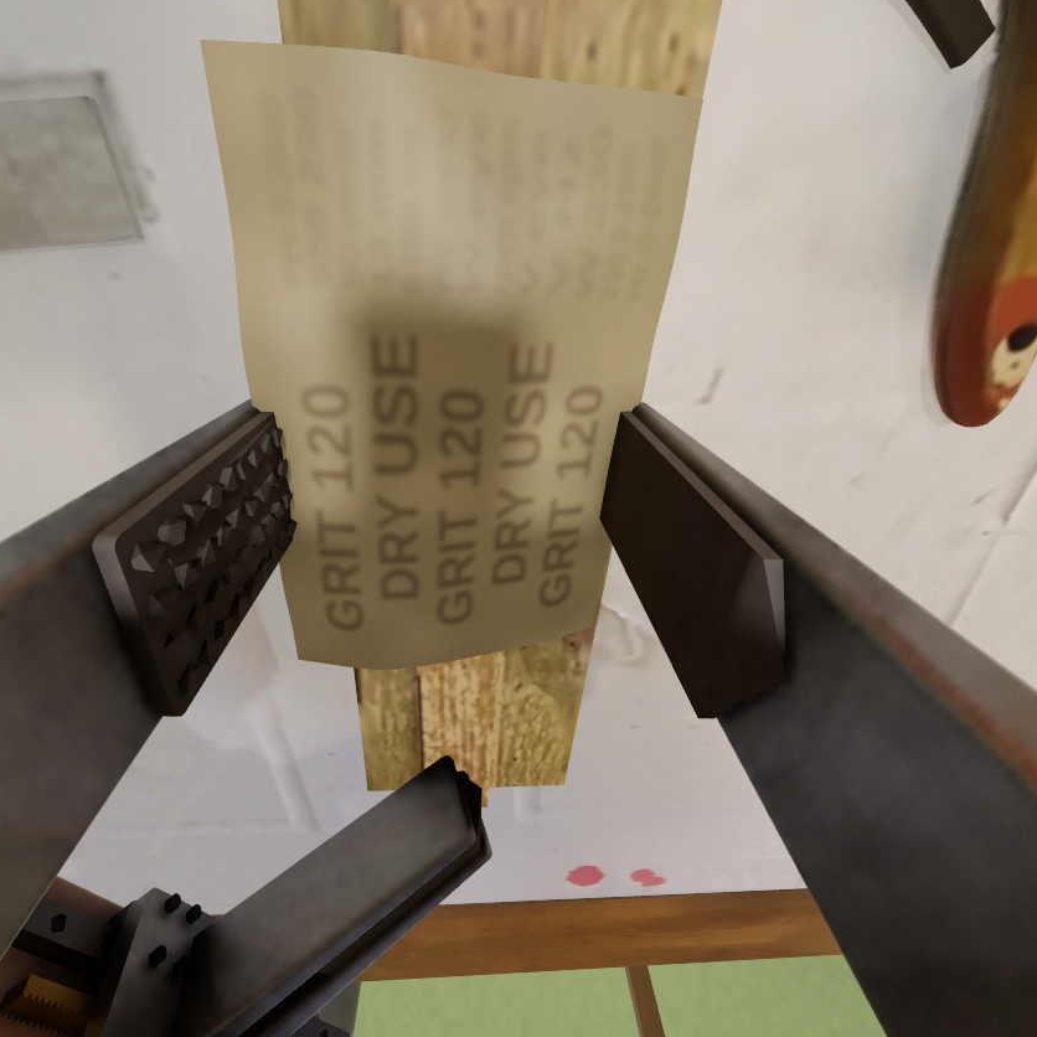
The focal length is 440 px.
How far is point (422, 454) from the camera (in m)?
0.077
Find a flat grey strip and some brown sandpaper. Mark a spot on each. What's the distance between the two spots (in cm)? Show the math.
Flat grey strip: at (32, 184), depth ≈ 10.0 cm
Brown sandpaper: at (538, 261), depth ≈ 6.8 cm
Gap across the image ≈ 11.6 cm
Depth gap = 10.0 - 6.8 = 3.2 cm
Distance = √(gap across the image² + depth gap²) = √(11.6² + 3.2²) = 12.0 cm
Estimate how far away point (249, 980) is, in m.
0.110
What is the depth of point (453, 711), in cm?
12.9
